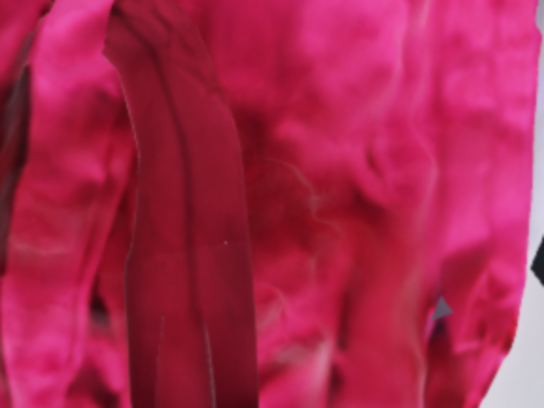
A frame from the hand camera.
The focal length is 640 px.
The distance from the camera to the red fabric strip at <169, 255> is 4.8 inches.
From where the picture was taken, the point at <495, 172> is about 9.6 inches away.
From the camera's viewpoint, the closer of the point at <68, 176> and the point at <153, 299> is the point at <153, 299>.
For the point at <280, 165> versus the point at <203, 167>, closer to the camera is the point at <203, 167>.
